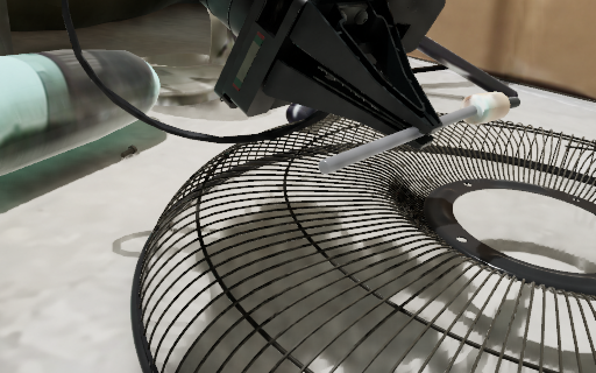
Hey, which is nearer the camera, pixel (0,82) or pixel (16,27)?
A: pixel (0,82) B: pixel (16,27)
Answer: A
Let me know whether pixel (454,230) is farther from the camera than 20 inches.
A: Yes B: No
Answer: B
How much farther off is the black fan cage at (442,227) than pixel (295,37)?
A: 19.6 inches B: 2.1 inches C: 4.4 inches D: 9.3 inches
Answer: C
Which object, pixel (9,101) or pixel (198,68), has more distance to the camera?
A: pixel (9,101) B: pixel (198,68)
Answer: B
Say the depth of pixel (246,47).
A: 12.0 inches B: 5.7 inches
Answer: A
